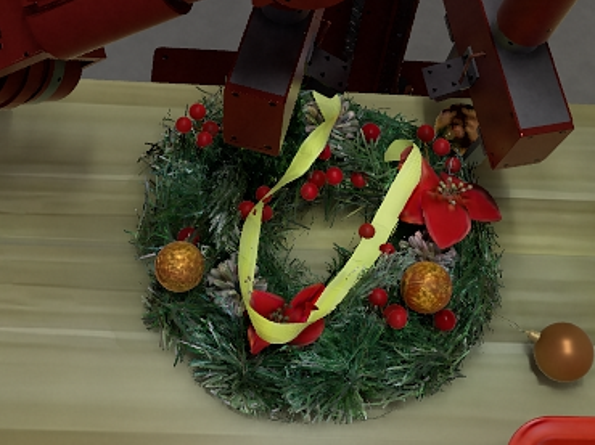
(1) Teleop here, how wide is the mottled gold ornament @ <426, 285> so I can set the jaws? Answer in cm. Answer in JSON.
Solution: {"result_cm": 3.9}
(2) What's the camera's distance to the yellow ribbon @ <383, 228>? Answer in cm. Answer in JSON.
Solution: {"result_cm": 80.7}
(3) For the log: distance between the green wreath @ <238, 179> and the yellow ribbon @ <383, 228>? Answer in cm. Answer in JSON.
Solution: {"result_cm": 12.4}
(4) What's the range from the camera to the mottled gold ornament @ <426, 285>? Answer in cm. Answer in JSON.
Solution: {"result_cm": 75.0}
